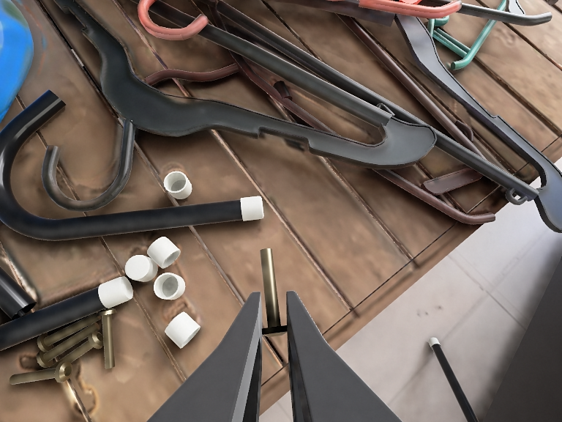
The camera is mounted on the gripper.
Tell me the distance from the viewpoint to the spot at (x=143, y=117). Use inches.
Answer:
The camera is 8.1 inches from the spot at (x=143, y=117).
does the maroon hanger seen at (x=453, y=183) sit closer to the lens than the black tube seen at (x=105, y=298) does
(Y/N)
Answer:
N
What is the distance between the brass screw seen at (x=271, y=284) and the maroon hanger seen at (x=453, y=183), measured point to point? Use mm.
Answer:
It comes to 156 millimetres.
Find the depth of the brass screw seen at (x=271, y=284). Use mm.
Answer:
Approximately 113 millimetres.
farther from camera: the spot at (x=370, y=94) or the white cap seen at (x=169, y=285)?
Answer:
My answer is the spot at (x=370, y=94).
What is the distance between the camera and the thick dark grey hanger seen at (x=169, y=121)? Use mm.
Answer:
Maybe 204 millimetres.
